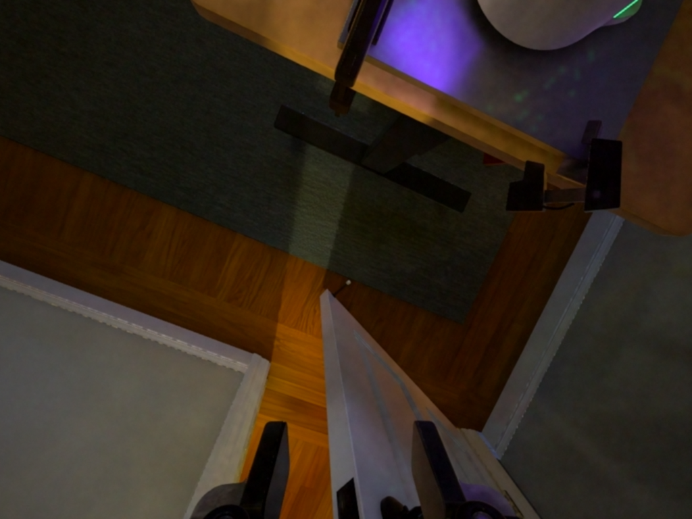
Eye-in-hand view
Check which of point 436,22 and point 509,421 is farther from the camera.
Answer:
point 509,421
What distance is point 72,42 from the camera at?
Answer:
about 1.025 meters
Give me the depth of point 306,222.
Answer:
about 1.161 meters
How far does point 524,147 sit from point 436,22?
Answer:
about 0.152 meters
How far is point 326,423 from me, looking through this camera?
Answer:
about 1.277 meters
